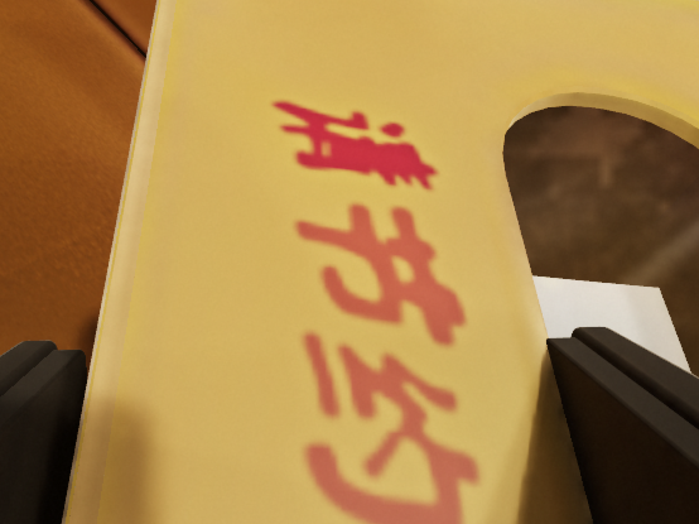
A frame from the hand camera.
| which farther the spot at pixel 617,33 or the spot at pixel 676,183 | the spot at pixel 676,183 |
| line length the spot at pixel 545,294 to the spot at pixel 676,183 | 7 centimeters |
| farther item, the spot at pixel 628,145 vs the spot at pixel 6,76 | the spot at pixel 6,76 |
